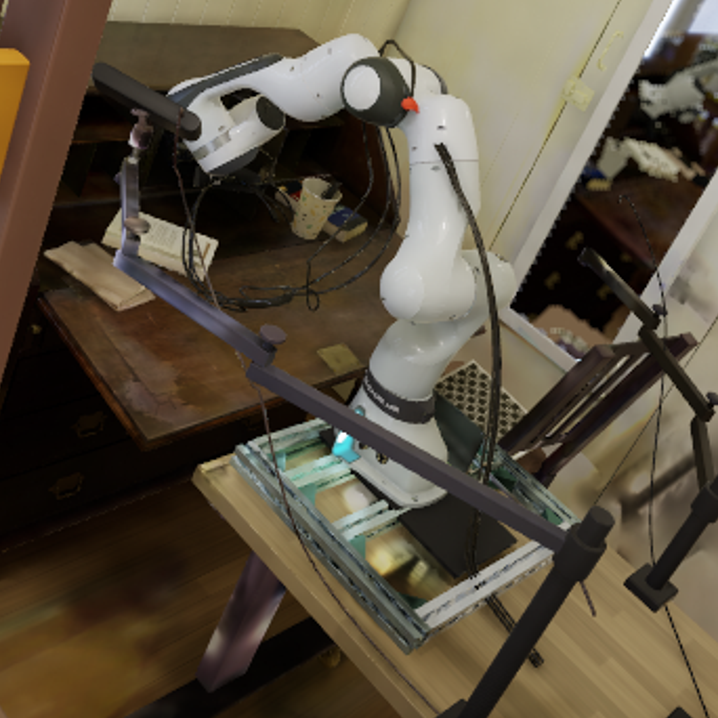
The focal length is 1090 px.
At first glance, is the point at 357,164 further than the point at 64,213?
Yes

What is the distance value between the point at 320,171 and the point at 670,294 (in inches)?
35.38

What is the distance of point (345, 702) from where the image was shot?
2.483 meters

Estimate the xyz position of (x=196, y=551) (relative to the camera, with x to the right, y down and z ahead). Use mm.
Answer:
(-388, 452, 2657)

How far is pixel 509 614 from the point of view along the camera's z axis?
1.706m

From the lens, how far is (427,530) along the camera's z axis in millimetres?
1768

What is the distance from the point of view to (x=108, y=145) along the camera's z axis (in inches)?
86.25

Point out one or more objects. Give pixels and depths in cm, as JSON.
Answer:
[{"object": "beige folded paper", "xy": [116, 292], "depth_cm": 187.7}, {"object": "chair", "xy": [637, 378], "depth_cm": 240.9}, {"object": "desk drawer", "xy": [19, 431], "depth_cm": 203.0}]

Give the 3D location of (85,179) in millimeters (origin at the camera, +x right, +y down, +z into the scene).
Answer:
(-529, -346, 2073)

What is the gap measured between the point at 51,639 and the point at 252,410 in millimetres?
788

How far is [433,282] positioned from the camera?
1.626 m

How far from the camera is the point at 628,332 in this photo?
8.762 feet

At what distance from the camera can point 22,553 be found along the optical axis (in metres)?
2.454

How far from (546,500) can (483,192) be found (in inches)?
45.62

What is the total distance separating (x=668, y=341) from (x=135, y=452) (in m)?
1.160

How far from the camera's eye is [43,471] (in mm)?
2169

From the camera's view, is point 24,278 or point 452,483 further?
point 452,483

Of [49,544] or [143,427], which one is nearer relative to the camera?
[143,427]
